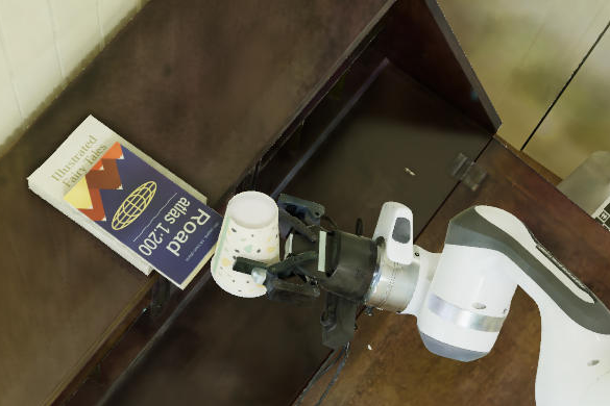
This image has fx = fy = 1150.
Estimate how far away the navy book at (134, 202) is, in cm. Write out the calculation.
True size ≈ 19.6 cm
Opposite edges: (90, 169), (209, 258)
Size in the image = √((209 − 90)² + (258 − 169)²) = 149 px
Depth = focal length × true size ÷ size in the image = 1150 × 19.6 ÷ 149 = 151.3 cm
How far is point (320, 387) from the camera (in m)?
1.75
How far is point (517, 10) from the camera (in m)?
2.41
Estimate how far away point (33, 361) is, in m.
1.45
